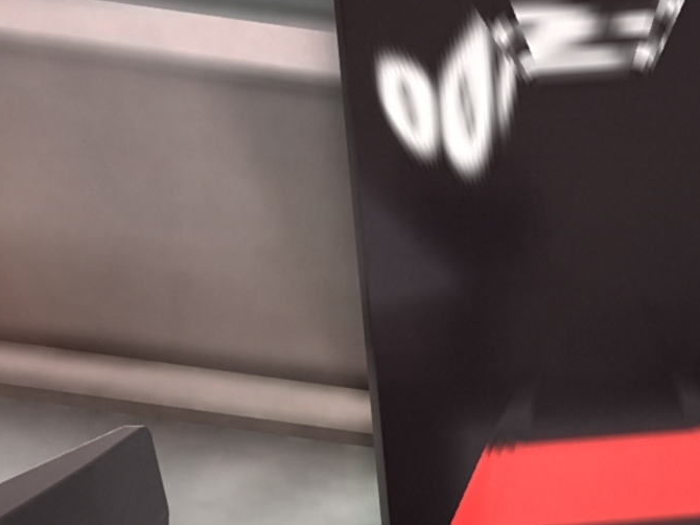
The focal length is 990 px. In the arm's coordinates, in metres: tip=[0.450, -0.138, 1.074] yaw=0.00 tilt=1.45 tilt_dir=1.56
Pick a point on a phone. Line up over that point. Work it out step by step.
Phone: pixel (676, 206)
Spot straight below the gripper: below the picture
Offset right in the picture ≈ 0.022 m
Offset up in the picture ≈ 0.048 m
Picture right, in the arm's axes = (cos(yaw), sin(yaw)) = (cos(0.00), sin(0.00)) = (1.000, 0.000)
Picture up, in the arm's axes = (-sin(yaw), cos(yaw)) = (0.000, 1.000)
Move = offset right × picture right + offset up × picture up = 0.022 × (1.000, 0.000) + 0.048 × (0.000, 1.000) = (0.022, 0.048) m
New position = tip + move = (0.450, -0.138) + (0.022, 0.048) = (0.472, -0.090) m
Length of the move = √(0.022² + 0.048²) = 0.053 m
Lined up already (within 0.02 m)? 0.053 ≥ 0.02, so no
